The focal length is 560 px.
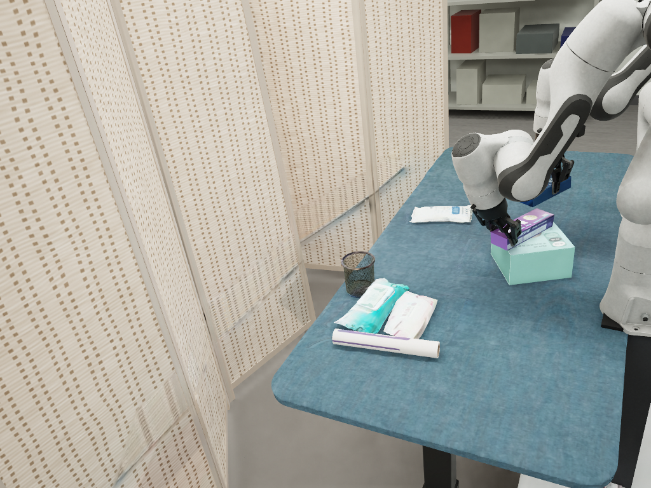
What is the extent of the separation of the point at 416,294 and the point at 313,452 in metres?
0.866

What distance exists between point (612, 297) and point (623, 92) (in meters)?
0.470

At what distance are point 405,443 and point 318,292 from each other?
3.407 feet

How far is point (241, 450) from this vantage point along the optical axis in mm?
2053

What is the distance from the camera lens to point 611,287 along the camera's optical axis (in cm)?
130.2

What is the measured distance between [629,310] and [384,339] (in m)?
0.550

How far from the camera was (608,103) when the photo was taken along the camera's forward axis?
1283mm

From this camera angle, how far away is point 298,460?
198.3 centimetres

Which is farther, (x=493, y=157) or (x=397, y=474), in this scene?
(x=397, y=474)

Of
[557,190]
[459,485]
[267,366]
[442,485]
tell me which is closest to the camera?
[442,485]

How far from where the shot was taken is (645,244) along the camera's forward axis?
1186mm

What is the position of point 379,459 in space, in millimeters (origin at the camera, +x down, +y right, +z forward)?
(746, 188, 1946)

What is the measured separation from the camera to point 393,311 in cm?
139.6

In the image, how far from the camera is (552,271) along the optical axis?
1463mm

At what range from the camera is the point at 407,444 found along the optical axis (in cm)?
198.4

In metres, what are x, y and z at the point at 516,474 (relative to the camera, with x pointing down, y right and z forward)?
(0.751, 0.623, 1.830)

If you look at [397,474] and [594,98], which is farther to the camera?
[397,474]
